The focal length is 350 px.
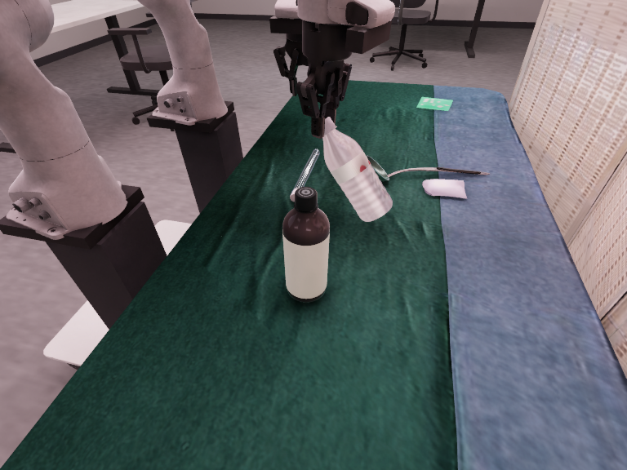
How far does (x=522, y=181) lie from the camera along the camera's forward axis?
2.583 feet

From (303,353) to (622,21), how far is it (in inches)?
40.44

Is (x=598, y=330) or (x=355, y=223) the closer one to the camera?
(x=598, y=330)

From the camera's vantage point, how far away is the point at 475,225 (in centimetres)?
67.6

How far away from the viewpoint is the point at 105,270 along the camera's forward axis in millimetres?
712

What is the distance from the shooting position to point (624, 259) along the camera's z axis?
55.4 cm

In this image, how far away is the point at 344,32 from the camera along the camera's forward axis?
0.476 meters

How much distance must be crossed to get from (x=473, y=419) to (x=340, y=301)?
0.230 meters

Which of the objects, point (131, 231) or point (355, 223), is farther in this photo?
point (131, 231)

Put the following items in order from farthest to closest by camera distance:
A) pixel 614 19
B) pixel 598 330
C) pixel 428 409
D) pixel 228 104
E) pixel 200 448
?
pixel 228 104 → pixel 614 19 → pixel 598 330 → pixel 428 409 → pixel 200 448

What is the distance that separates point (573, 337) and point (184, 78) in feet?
3.382

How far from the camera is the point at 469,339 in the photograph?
492mm

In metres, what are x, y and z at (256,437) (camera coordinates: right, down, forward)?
(-0.066, 0.235, 0.401)

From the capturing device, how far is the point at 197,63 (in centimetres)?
92.8

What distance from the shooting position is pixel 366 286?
56.5 centimetres

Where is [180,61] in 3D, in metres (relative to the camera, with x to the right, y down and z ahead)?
(-0.352, -0.461, 0.921)

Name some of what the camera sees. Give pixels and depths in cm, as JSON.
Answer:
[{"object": "green packet", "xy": [426, 101], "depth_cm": 113.7}, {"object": "clear plastic bottle", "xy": [336, 157], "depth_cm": 58.5}, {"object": "ladle", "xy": [381, 172], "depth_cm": 81.7}, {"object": "dark brown bottle", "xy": [312, 284], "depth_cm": 50.9}, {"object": "test tube", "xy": [305, 174], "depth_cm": 79.1}]

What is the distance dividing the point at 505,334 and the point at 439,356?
10.9 cm
